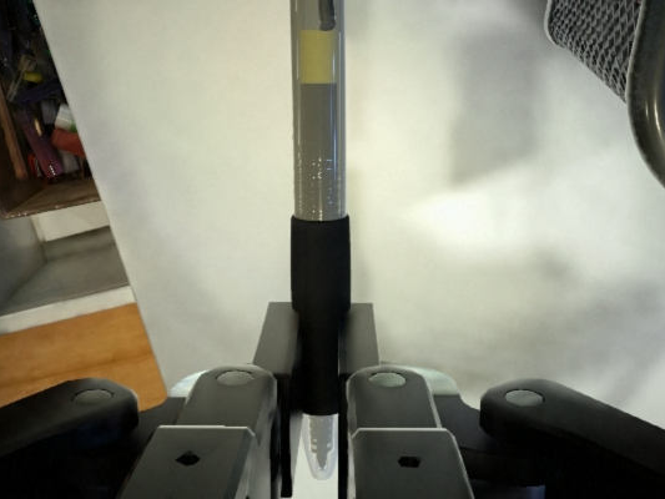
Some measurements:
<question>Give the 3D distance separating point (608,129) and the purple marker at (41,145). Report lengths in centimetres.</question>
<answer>42 cm.</answer>
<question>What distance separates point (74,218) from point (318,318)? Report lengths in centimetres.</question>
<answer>52 cm.</answer>
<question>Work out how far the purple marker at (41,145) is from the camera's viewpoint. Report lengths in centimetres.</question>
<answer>53 cm.</answer>
